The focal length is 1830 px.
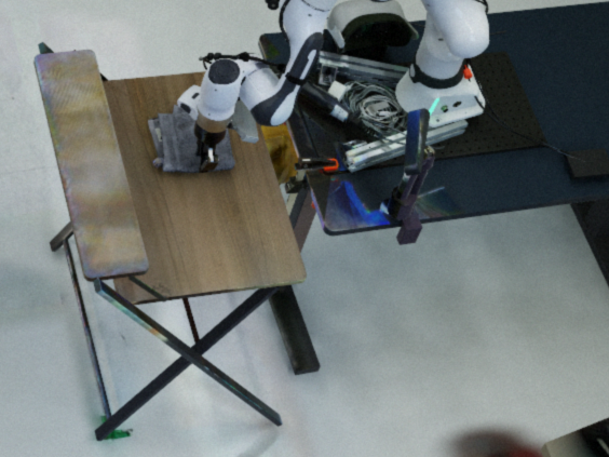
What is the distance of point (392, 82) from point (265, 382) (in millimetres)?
912

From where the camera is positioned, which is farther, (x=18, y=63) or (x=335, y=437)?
(x=18, y=63)

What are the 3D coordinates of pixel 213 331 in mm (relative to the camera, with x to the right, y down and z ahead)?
(-220, 248, 4414)

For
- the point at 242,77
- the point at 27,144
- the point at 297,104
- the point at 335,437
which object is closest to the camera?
the point at 242,77

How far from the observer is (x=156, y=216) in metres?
4.282

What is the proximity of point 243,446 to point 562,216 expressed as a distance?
4.196 ft

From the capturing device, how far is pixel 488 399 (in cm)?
503.5

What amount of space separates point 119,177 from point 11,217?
3.159 feet

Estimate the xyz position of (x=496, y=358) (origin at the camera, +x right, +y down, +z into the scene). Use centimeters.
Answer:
(53.5, 36.2, 511.5)

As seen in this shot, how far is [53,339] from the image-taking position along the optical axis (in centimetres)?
485.7

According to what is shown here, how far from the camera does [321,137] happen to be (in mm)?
4443

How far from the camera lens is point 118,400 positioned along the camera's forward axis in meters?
4.797

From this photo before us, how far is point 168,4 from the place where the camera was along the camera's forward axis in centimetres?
558.2

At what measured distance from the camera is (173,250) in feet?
13.912

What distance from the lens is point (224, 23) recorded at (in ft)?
18.328

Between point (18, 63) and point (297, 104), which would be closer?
point (297, 104)

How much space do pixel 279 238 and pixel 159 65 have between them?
1.290 meters

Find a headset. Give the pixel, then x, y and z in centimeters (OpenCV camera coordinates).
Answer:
(369, 28), at (16.2, -49.4, 454.2)
